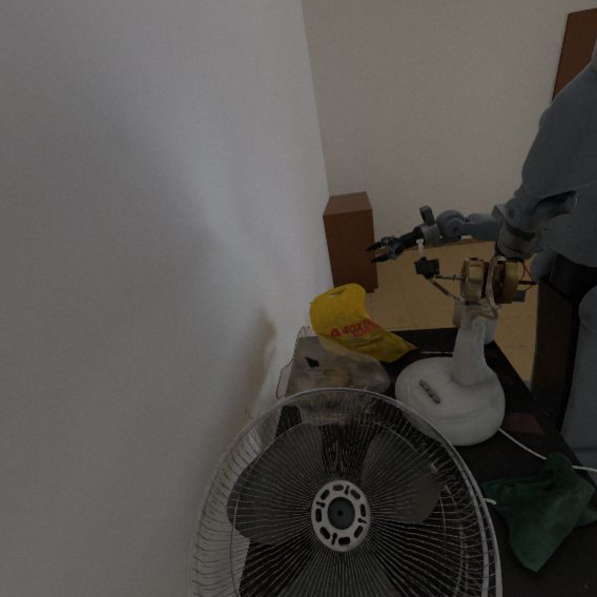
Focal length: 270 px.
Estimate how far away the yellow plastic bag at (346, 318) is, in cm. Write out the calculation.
True size ≈ 28.3 cm
Endpoints: (324, 293), (385, 361)
Size in pixels = √((385 − 324)² + (361 − 293)²) = 91 px
Depth = focal length × true size / size in pixels = 270 × 28.3 / 91 = 84.0 cm
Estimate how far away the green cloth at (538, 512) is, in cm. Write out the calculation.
True size ≈ 13.8 cm
Endpoints: (509, 527), (593, 487)
Size in pixels = √((593 − 509)² + (527 − 487)²) = 93 px
Depth = focal length × true size / size in pixels = 270 × 13.8 / 93 = 40.1 cm
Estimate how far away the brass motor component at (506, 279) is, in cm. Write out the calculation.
True size ≈ 7.3 cm
Endpoints: (506, 303), (507, 261)
Size in pixels = √((507 − 506)² + (303 − 261)²) = 42 px
Depth = focal length × true size / size in pixels = 270 × 7.3 / 42 = 46.9 cm
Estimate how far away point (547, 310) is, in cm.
78.6
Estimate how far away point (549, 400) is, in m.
0.892
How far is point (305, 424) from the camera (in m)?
0.566
